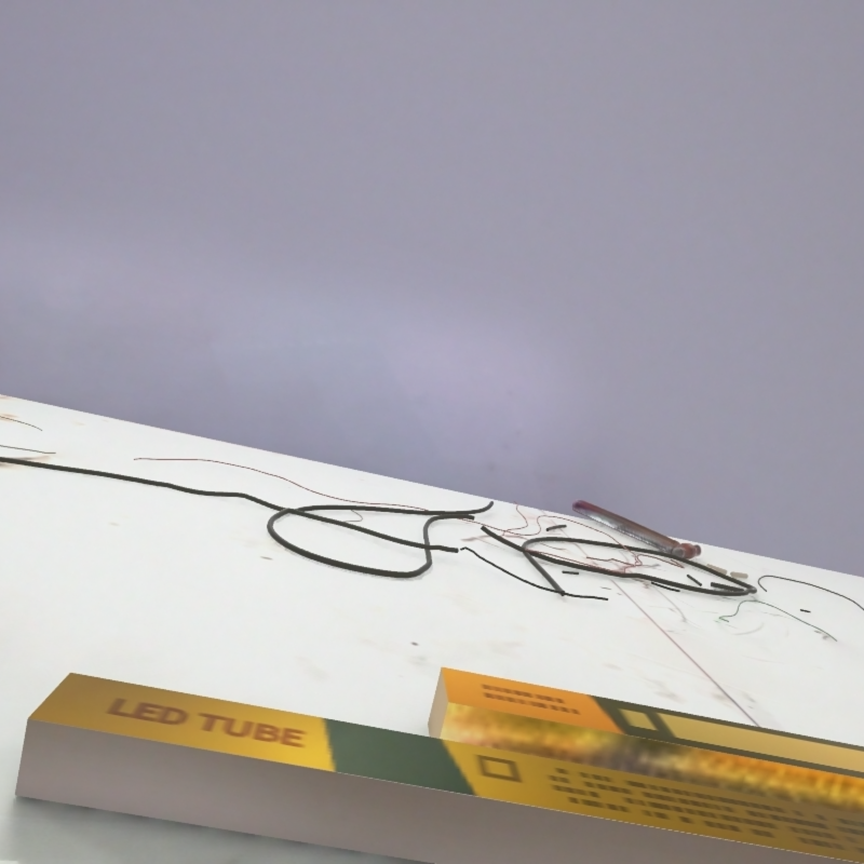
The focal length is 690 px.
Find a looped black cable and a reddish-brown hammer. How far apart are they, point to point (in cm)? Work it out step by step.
Looped black cable: at (313, 557), depth ≈ 79.6 cm
Reddish-brown hammer: at (588, 511), depth ≈ 144.0 cm
Difference in the image plane ≈ 48.2 cm
Depth difference = 144.0 − 79.6 = 64.4 cm
Distance = √(difference in the image plane² + depth difference²) = √(48.2² + 64.4²) = 80.4 cm
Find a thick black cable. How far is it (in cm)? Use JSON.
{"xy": [548, 558], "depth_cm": 101.9}
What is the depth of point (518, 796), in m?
0.368
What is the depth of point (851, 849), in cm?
38.9
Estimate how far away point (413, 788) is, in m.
0.357
